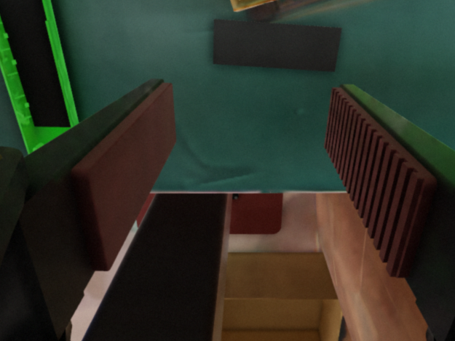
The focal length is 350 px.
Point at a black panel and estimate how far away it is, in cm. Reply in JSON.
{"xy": [279, 51], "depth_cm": 26.3}
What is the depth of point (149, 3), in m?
0.25
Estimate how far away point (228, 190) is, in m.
0.32
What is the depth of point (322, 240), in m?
1.12
